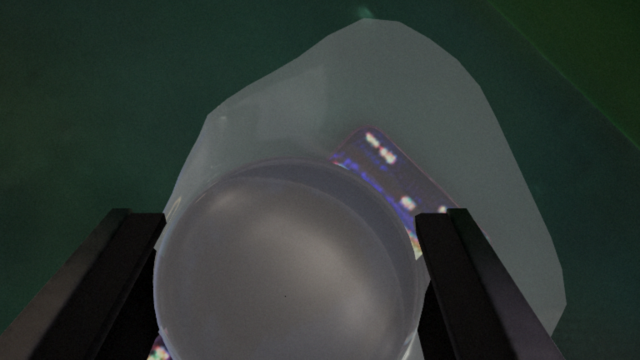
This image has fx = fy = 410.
Given the surface at <463, 352> and the surface at <45, 83>, return the one closer to the camera.
The closer one is the surface at <463, 352>.

How far into the scene is the surface at <597, 356>, counting from the camera?
Estimated at 16.9 centimetres.

Range to the surface at <63, 175>?
That's 16.2 centimetres.

What's the depth to the surface at <598, 292>?
About 16.9 centimetres.

What's the length of the vector from the surface at <284, 59> to the surface at <45, 83>?
Best guess: 9.4 centimetres.

